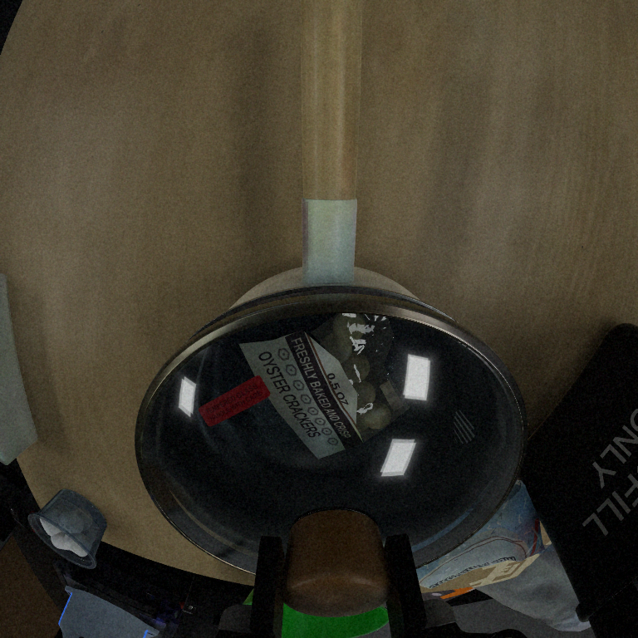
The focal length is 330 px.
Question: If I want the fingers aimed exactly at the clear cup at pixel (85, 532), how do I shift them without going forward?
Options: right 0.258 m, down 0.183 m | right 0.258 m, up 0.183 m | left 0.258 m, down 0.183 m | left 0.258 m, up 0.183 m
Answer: left 0.258 m, down 0.183 m

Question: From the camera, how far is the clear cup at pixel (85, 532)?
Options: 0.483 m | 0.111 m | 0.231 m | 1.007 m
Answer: 0.231 m

